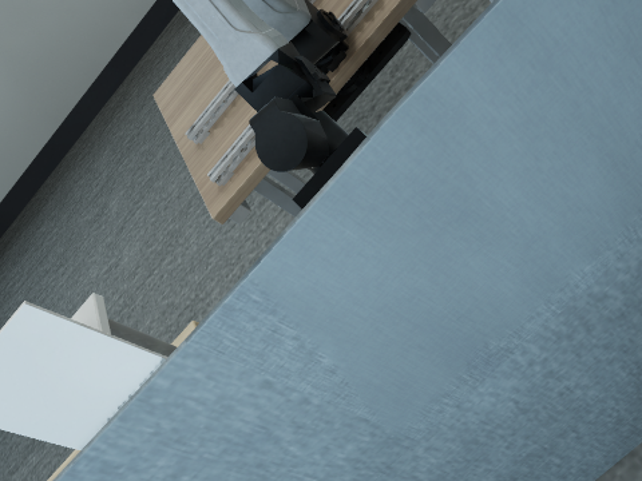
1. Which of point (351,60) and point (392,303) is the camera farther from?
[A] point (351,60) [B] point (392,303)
A
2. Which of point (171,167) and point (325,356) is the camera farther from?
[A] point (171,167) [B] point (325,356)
A
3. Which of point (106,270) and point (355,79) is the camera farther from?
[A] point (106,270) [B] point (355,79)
A
